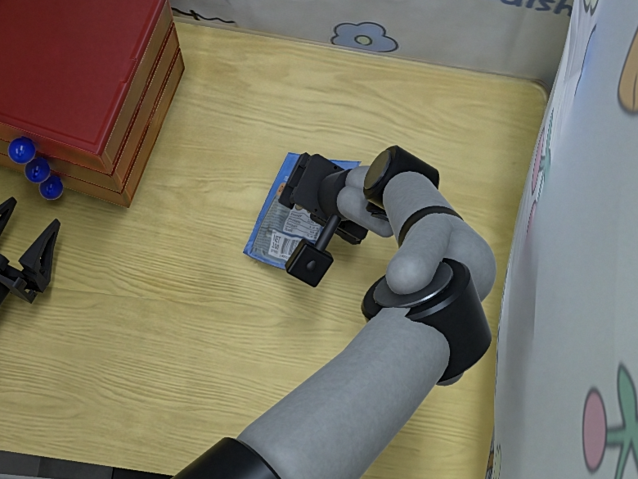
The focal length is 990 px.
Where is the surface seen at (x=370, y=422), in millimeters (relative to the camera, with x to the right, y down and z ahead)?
(35, 122, 657)

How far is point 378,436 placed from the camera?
26.06 inches

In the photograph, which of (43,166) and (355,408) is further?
(43,166)

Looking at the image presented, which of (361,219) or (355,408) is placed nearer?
(355,408)

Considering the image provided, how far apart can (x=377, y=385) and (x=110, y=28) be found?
2.119 ft

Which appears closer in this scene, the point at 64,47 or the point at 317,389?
the point at 317,389

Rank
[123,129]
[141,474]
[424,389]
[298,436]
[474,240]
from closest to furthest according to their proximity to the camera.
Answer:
[298,436], [424,389], [474,240], [123,129], [141,474]

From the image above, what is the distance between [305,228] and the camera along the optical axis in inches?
49.15

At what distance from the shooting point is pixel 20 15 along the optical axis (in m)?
1.14

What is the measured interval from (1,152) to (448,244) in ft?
2.26

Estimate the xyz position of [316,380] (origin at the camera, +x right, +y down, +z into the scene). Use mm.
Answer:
(-2, 96, 673)

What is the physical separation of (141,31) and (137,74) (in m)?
0.05

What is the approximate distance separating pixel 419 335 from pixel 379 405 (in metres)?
0.07

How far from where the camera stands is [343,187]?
3.644 feet

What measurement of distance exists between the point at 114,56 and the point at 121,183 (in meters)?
0.17

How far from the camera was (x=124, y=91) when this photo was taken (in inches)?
44.15

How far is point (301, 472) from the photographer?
61.9 centimetres

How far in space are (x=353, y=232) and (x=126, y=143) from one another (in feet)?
0.96

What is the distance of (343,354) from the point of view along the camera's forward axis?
0.69 meters

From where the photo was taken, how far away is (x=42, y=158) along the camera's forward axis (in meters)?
1.20

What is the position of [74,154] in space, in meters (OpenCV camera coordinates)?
(-0.279, -0.097, 1.133)

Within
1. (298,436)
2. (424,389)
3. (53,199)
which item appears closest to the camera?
(298,436)

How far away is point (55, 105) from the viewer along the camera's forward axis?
1115mm
